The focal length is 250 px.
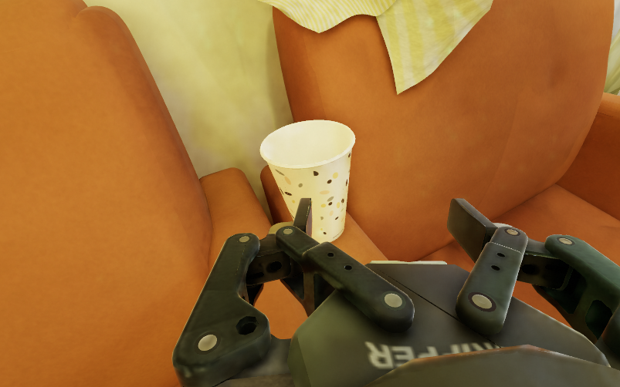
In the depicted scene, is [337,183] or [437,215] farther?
[437,215]

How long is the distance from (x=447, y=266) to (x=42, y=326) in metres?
0.329

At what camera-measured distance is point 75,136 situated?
0.727 feet

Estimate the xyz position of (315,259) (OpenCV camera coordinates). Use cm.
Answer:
(0.3, 2.3, 9.1)

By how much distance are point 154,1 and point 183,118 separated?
0.144m

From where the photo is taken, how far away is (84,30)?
219mm

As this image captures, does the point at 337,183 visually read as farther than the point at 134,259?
No

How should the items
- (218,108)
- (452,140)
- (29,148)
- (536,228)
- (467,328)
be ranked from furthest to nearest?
(536,228) > (218,108) > (452,140) > (29,148) > (467,328)

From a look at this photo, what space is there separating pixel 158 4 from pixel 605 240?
2.630ft

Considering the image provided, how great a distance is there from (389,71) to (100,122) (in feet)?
0.934

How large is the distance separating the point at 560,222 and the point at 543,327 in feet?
1.955

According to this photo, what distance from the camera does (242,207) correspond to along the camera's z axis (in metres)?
0.346

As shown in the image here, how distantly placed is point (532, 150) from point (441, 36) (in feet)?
0.940

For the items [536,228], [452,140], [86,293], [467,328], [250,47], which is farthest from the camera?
[536,228]

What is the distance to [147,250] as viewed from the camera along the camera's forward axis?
0.848 feet

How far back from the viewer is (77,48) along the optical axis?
0.708ft

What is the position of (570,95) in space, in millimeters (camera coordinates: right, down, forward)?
(437, -163, 382)

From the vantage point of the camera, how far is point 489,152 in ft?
1.169

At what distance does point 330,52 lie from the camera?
260 mm

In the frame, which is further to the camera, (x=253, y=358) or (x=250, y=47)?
(x=250, y=47)

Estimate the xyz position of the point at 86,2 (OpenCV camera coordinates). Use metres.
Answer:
(-0.228, -0.199, 0.273)

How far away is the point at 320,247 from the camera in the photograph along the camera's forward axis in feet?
0.318

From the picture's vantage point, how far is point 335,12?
0.245m
